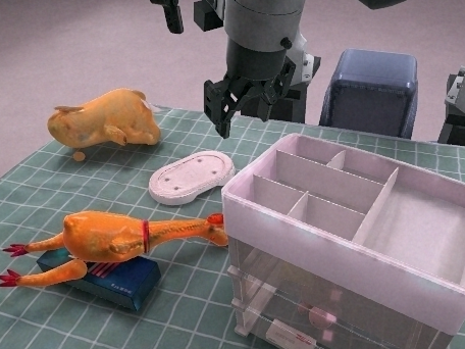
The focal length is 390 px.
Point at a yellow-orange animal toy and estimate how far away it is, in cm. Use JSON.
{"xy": [72, 125], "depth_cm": 72.3}
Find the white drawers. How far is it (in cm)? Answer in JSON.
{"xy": [316, 244], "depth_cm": 31.1}
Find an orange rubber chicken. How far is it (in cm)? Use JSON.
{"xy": [79, 231], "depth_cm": 50.6}
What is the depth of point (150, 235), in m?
0.55
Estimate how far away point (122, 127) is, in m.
0.74
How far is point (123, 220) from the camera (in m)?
0.54
